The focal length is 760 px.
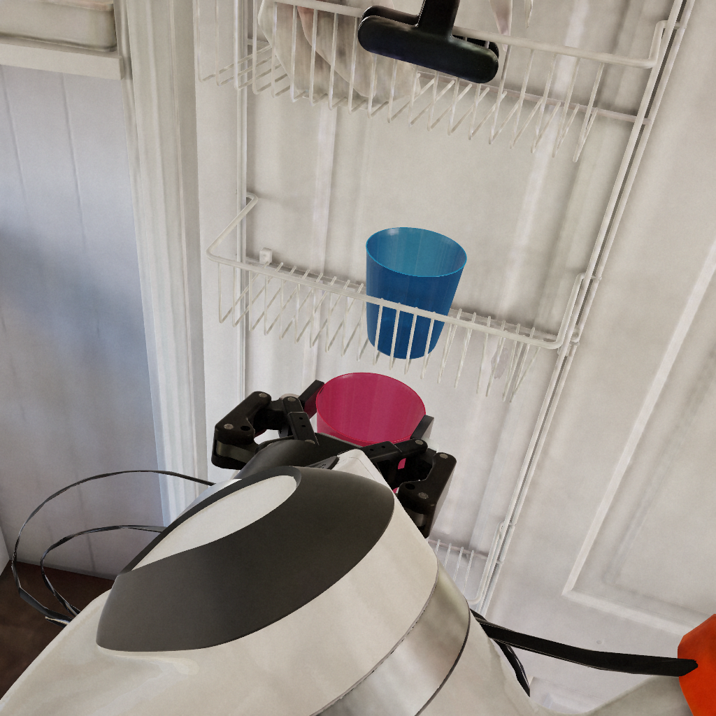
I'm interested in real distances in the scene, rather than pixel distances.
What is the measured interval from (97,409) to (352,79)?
3.407 ft

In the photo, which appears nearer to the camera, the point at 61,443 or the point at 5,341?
the point at 5,341

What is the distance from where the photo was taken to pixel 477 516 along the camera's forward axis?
835mm

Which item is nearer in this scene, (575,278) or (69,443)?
(575,278)

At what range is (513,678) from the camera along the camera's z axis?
10.17 inches

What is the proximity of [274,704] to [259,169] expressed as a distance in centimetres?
52.7

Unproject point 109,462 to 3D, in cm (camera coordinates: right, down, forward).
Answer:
(-47.0, 19.8, 144.3)

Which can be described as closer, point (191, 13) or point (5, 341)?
point (191, 13)

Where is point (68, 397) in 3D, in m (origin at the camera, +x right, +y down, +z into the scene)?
(-0.516, 0.070, 1.358)

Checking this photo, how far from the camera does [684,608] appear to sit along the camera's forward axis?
819mm

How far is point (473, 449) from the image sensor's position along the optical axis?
78.3cm

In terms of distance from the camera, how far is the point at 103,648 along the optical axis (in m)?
0.250

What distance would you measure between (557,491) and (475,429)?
10.4cm

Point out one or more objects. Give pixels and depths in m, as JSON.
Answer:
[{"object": "black bag clip", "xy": [401, 33], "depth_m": 0.432}]

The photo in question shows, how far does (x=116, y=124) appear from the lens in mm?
1042

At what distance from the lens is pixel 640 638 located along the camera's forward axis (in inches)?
33.62

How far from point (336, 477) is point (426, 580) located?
0.145 feet

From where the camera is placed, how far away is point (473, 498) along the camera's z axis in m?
0.823
